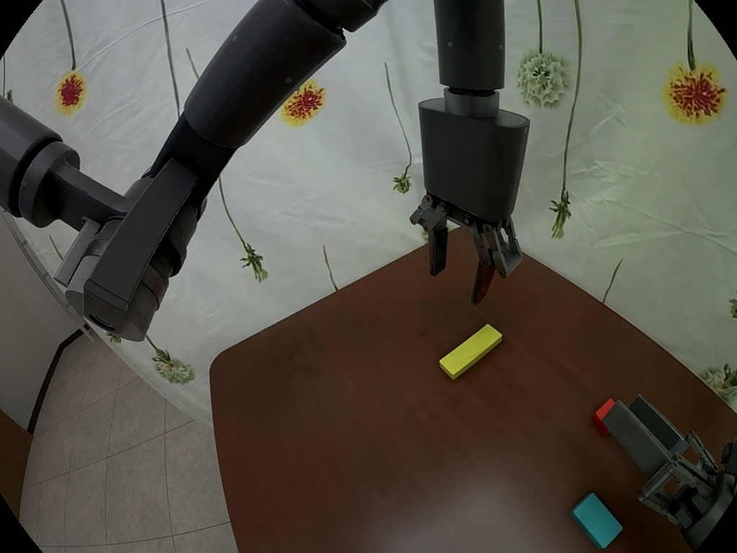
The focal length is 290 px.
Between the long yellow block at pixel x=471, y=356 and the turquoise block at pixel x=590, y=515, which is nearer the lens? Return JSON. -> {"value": "turquoise block"}
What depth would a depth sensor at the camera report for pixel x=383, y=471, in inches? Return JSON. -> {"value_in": 10.9}
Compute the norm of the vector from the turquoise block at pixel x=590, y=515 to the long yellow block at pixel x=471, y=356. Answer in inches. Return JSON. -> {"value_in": 9.6}
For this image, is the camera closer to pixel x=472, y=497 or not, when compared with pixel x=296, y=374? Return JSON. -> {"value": true}
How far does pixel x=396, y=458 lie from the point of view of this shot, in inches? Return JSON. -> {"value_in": 11.2}
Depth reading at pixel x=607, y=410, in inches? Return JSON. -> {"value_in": 9.0}
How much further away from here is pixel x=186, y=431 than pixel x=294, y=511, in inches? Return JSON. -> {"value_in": 36.6}
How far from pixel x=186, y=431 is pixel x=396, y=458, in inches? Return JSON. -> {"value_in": 57.6}
